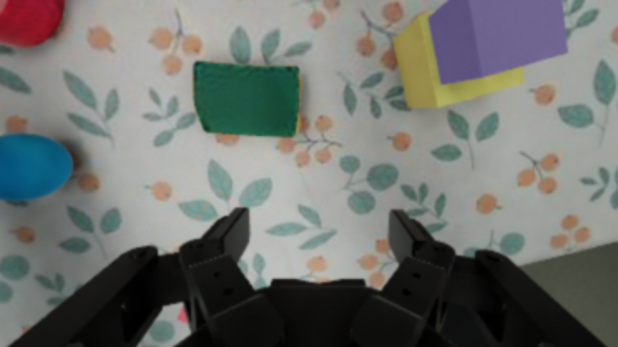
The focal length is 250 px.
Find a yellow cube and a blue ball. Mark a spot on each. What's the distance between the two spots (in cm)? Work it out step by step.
Yellow cube: pixel (419, 37), depth: about 19.2 cm
Blue ball: pixel (5, 168), depth: about 20.7 cm
Offset across the image: about 35.4 cm
Depth offset = 20.7 - 19.2 = 1.5 cm
Total distance = sqrt(offset across the image^2 + depth offset^2) = sqrt(35.4^2 + 1.5^2) = 35.4 cm
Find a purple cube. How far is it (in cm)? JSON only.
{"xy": [512, 30], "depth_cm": 13.8}
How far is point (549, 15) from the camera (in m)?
0.137
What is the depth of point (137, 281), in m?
0.081
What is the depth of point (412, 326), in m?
0.055
